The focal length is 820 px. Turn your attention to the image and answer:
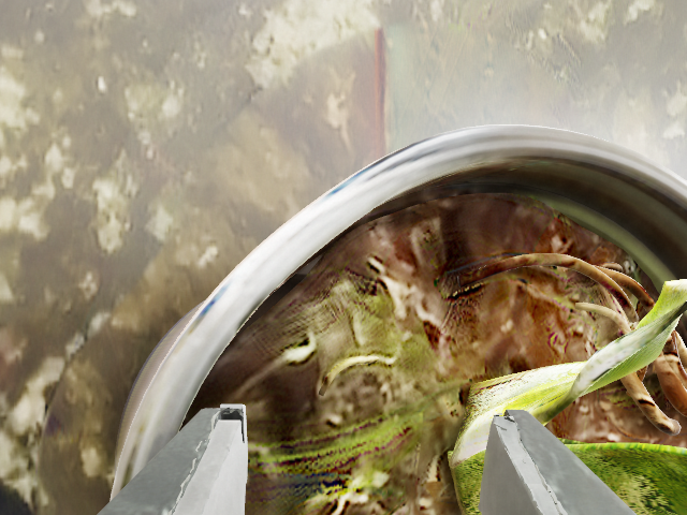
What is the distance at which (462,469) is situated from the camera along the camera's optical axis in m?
0.14

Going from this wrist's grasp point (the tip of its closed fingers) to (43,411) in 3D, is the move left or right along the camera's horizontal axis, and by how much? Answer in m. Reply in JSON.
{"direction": "left", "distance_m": 0.076}

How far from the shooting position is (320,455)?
0.13 metres

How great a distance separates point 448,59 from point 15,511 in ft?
0.58

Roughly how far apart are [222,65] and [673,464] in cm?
16.6

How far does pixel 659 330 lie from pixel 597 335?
82 mm

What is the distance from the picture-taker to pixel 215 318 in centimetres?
11.1

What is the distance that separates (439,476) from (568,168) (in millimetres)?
58

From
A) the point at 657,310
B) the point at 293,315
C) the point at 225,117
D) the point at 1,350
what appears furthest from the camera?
the point at 225,117

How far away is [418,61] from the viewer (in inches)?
10.02

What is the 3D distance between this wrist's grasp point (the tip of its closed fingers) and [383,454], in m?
0.04

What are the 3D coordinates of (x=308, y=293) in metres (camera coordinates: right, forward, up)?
(-0.006, 0.130, -0.006)

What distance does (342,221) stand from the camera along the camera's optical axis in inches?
4.76

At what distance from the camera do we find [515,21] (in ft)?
0.89

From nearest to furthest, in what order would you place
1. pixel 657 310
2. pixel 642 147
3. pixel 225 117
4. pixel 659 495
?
pixel 657 310 → pixel 659 495 → pixel 225 117 → pixel 642 147

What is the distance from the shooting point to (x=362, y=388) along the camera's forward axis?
134 millimetres

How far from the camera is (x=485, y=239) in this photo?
146 mm

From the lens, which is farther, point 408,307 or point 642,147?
point 642,147

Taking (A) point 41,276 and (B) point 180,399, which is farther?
(A) point 41,276

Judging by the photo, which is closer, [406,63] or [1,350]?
[1,350]

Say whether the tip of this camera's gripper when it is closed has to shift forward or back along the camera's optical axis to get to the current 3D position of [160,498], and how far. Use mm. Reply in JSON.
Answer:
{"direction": "back", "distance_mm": 26}

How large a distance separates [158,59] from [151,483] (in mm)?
164

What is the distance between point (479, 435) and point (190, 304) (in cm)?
11.9

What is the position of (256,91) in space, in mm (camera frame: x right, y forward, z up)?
(-25, 231, 47)

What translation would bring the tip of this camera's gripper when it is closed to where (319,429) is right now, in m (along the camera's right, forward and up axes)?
(-0.006, 0.032, -0.004)

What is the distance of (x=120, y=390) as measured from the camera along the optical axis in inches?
8.28

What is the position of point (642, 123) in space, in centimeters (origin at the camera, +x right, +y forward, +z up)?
(10.7, 29.4, 4.8)
